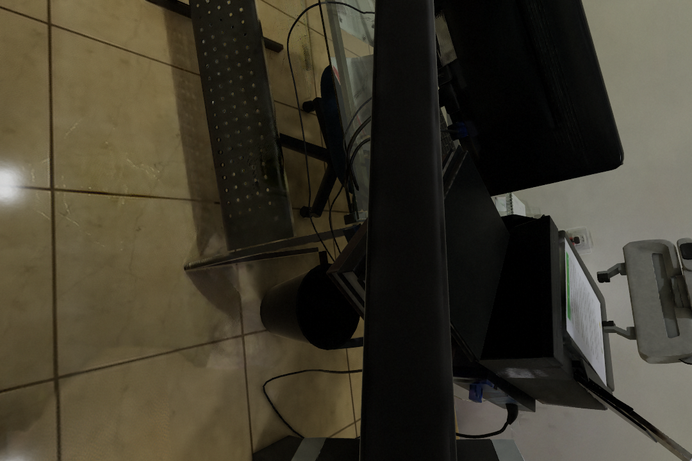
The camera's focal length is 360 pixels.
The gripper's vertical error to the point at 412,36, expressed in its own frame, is 4.0 inches up.
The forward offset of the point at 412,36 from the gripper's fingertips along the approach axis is 0.3 inches.
